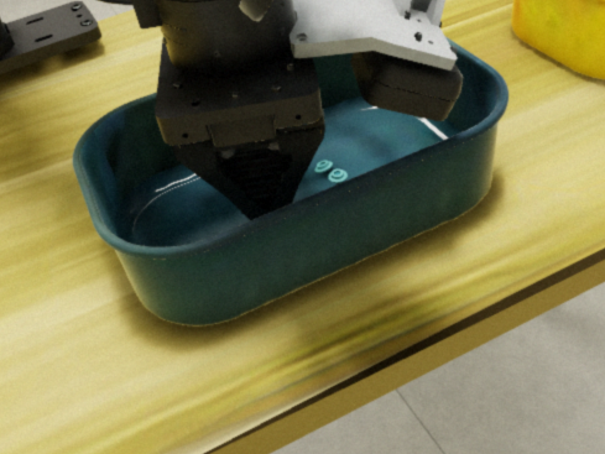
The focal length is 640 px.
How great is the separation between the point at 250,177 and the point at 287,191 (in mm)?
20

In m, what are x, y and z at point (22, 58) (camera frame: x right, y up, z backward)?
(-0.224, 0.135, -0.515)

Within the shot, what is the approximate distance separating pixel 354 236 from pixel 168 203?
5.11 inches

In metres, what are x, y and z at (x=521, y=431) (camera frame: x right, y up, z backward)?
(0.353, -0.329, -1.028)

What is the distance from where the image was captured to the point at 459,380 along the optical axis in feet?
3.64

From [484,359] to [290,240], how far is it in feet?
3.04

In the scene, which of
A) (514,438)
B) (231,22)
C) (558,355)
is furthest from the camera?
(558,355)

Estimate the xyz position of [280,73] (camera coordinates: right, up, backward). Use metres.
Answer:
(-0.009, 0.062, -0.259)

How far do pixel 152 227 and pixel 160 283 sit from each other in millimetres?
87

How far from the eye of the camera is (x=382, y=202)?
310 millimetres

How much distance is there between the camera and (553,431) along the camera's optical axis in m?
1.02

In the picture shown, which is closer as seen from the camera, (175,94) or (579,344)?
(175,94)

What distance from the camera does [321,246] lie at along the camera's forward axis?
1.018 ft

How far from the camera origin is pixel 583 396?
41.61 inches

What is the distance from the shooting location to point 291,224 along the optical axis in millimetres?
292

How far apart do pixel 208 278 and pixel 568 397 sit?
94.4 centimetres

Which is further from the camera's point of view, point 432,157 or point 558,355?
point 558,355

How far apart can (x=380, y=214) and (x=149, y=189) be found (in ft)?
0.51

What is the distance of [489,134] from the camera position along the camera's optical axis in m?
0.32

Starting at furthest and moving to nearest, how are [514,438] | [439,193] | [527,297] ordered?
[514,438], [439,193], [527,297]

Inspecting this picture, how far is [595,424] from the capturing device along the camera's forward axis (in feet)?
3.34

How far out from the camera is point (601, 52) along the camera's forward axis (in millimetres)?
409
